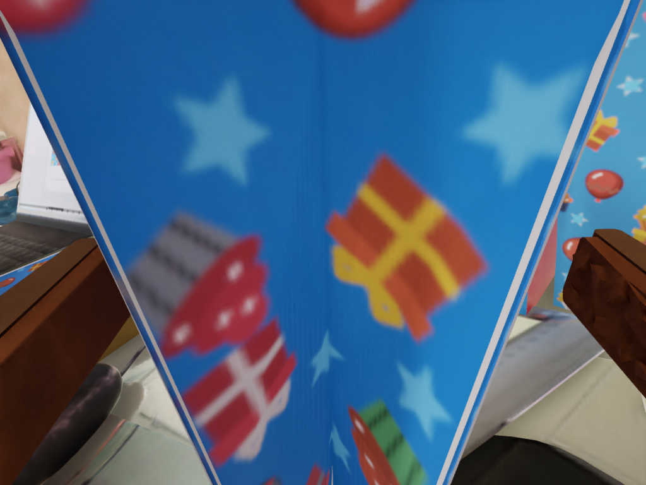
Tell me which of the spot at pixel (x=588, y=448) and the spot at pixel (x=369, y=435) is more distant from the lens.
the spot at pixel (x=588, y=448)
Tell me if the spot at pixel (x=510, y=482) is beyond 23 cm from the camera. (Y/N)
N
Please report the distance between the lens and the spot at pixel (x=357, y=455).
5.8 cm
how far is the spot at pixel (x=588, y=448) from the spot at pixel (x=132, y=161) in real life
21.0 cm
Does the spot at pixel (x=132, y=161) sit beyond the 5 cm mark from the camera? (Y/N)
N
What distance is the spot at pixel (x=49, y=364) from the camera at?
4.8 cm
Let me know the depth of the spot at pixel (x=66, y=479).
20.3 cm
